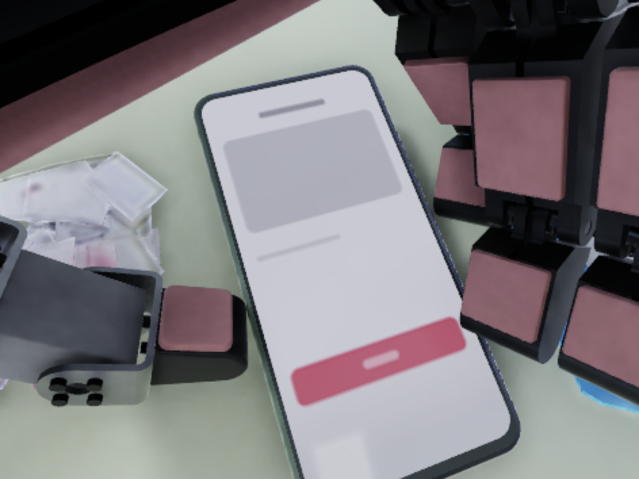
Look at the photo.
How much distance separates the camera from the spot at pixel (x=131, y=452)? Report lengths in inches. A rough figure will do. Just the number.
6

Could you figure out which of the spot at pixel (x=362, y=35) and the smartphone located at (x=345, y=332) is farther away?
spot at pixel (x=362, y=35)

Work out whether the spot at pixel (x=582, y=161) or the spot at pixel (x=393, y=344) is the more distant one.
spot at pixel (x=393, y=344)

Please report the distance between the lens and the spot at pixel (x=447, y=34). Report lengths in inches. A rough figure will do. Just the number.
5

